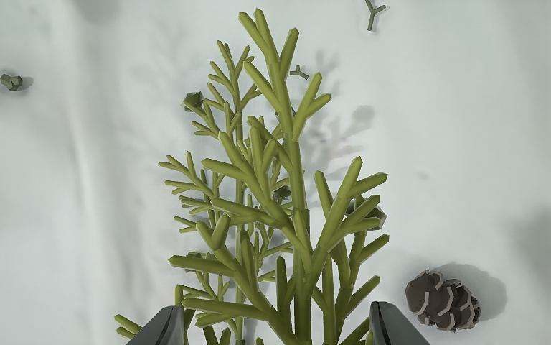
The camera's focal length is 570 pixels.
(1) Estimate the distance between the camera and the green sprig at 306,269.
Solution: 0.092 meters
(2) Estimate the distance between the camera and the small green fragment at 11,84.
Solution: 0.205 meters
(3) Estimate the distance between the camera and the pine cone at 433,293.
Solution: 0.180 meters
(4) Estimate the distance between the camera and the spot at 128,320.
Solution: 0.102 meters
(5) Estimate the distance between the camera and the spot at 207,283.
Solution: 0.188 meters
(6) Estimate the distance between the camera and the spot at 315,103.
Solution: 0.092 meters
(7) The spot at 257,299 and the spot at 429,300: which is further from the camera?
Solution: the spot at 429,300
